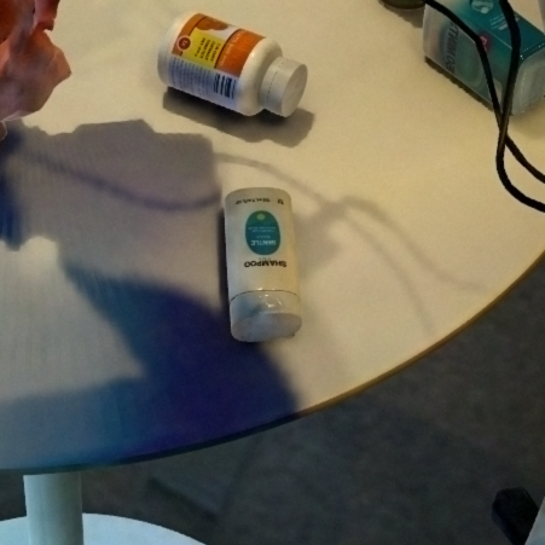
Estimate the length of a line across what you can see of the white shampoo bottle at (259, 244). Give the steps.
True size ≈ 4.5 cm
Opposite edges: (226, 246), (294, 242)
Size in the image = sqrt((294 - 226)^2 + (246 - 242)^2) = 68 px
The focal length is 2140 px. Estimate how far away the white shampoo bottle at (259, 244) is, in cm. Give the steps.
Distance from the camera = focal length * true size / size in the image = 2140 * 4.5 / 68 = 141.6 cm
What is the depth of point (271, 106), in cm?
147.5
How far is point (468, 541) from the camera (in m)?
2.56
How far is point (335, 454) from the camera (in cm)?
264.6
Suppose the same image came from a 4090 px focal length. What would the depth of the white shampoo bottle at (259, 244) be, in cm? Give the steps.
Distance from the camera = focal length * true size / size in the image = 4090 * 4.5 / 68 = 270.7 cm
